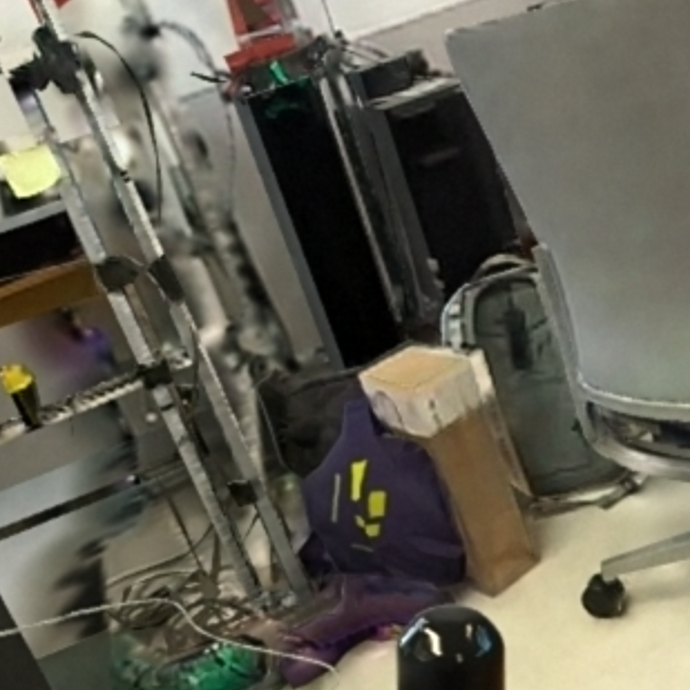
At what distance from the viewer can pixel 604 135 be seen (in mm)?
1272

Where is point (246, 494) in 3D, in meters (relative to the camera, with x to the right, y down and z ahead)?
(-0.185, 0.289, 2.163)

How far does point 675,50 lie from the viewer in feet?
3.78

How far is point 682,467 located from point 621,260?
29.6cm

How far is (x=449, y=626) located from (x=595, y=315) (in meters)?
1.33

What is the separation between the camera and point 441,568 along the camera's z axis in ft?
6.90

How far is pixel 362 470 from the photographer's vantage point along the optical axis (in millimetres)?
2061

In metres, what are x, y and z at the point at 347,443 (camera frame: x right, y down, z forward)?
(0.007, 0.185, 2.091)

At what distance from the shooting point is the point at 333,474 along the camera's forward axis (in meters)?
2.12

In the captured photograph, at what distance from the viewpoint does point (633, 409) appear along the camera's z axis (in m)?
1.44

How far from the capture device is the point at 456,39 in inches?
53.35

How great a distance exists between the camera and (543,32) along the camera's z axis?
1.22m

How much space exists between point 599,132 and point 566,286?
0.923 feet

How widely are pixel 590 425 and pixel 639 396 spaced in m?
0.18
